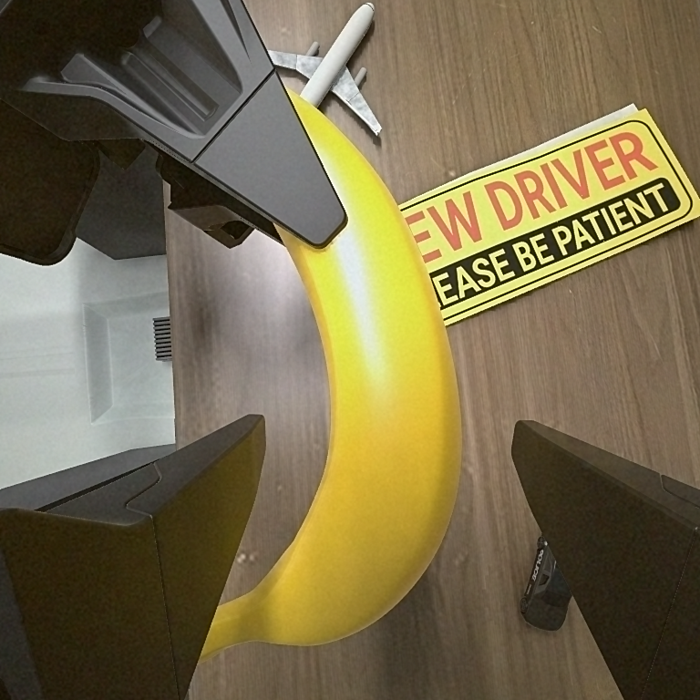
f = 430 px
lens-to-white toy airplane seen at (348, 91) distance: 13.2 inches.
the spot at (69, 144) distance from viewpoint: 5.7 inches.
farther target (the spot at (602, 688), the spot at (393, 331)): The spot at (602, 688).
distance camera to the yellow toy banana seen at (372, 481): 4.0 inches.
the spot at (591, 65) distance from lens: 14.1 inches.
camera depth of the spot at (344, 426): 4.1 inches.
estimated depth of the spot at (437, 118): 13.6 inches.
